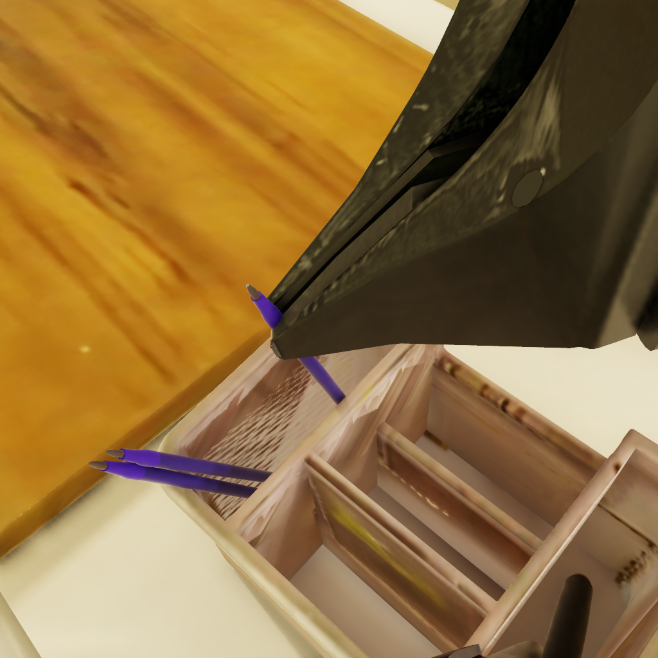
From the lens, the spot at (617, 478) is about 0.22 m away.
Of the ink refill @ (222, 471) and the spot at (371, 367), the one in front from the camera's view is the ink refill @ (222, 471).
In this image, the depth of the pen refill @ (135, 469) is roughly 0.18 m.
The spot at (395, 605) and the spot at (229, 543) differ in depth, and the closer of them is the spot at (229, 543).
